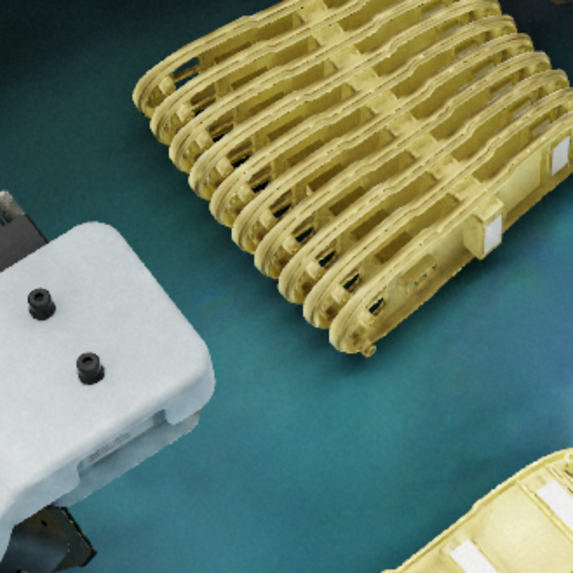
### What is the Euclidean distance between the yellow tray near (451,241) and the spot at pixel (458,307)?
0.7 inches

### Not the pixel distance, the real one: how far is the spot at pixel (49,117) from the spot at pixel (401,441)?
5.4 inches

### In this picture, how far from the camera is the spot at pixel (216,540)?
39.9 inches

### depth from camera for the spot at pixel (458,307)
41.0 inches

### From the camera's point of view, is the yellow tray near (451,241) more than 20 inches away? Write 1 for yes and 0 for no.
1

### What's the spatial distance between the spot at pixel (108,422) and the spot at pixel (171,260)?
8.7 inches

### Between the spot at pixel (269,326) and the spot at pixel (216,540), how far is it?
2.5 inches

